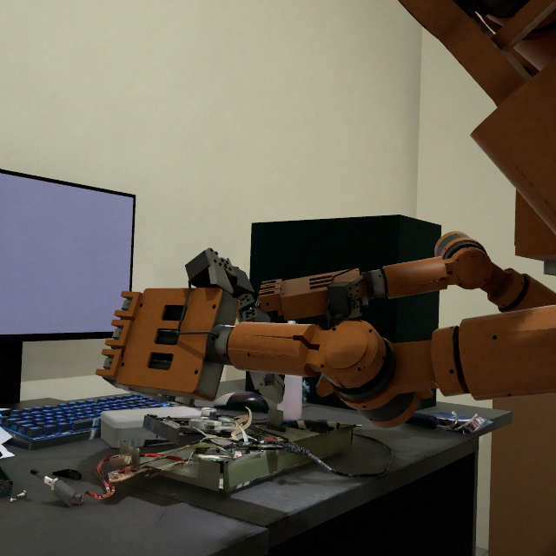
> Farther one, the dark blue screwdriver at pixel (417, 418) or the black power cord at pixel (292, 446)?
The dark blue screwdriver.
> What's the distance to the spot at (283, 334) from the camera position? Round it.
0.61 m.
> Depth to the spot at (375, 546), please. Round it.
1.56 m.
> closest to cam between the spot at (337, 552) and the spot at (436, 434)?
The spot at (436, 434).
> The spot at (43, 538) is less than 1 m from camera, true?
Yes.
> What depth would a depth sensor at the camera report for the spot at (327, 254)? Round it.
1.41 m.
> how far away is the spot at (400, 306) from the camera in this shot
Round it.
1.31 m.
